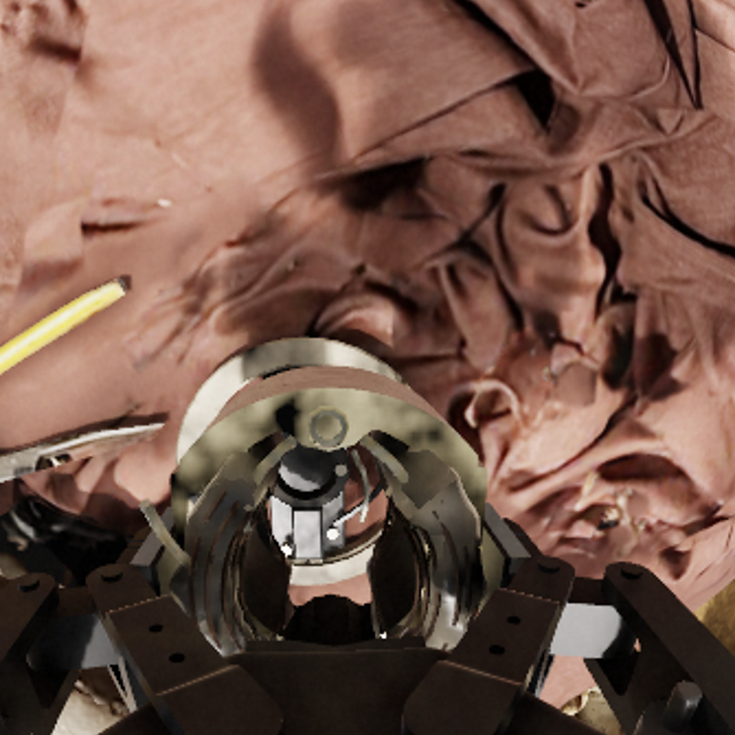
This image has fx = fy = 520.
1. If I want the fingers aimed exactly at the yellow rod, how do I shift them without going forward, in mm?
left by 139; up by 52
2. Depth reading at the yellow rod, in mm? Digits only.
193
